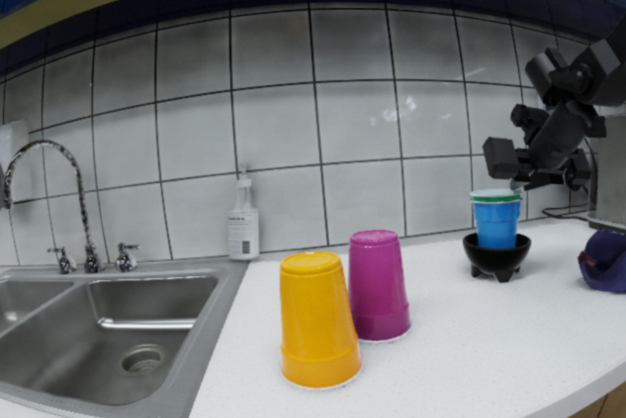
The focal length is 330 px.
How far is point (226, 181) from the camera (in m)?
0.75
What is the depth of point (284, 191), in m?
0.77
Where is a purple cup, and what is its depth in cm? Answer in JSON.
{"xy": [382, 322], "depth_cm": 35.2}
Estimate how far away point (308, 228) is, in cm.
79.2
